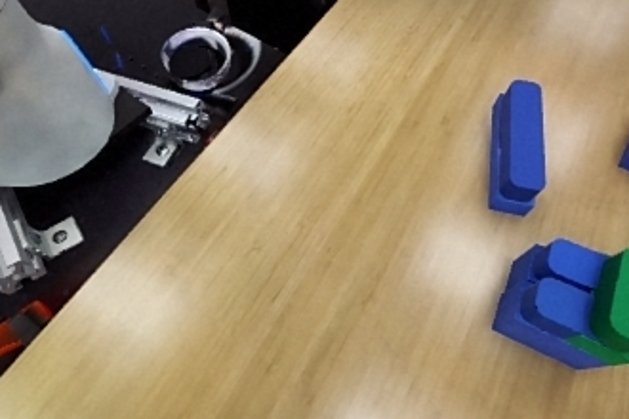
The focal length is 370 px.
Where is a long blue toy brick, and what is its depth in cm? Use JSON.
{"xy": [527, 157], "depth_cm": 30.5}
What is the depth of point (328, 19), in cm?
45.9
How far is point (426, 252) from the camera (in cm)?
31.0
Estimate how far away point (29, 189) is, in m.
0.430
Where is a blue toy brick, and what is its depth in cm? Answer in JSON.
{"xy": [523, 315], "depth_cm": 24.4}
